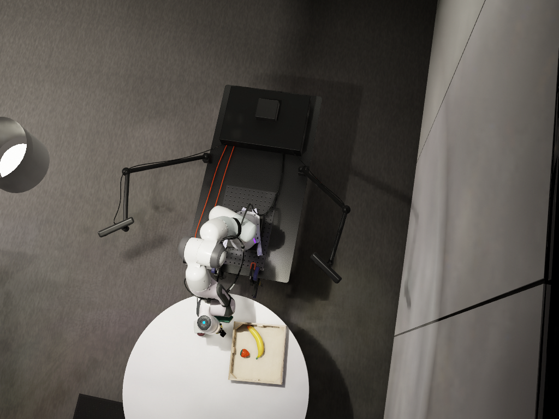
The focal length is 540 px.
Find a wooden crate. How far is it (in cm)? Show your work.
Position in the image: (240, 366)
Endpoints: (255, 382), (260, 323)
Span in the image = √((260 − 255)² + (382 − 323)²) = 59 px
Actual span ≈ 30.1 cm
Distance from the camera = focal length × actual span ÷ span in the image = 540 × 30.1 ÷ 59 = 275.5 cm
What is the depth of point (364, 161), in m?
3.901
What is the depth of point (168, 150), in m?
4.081
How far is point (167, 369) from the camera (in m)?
2.921
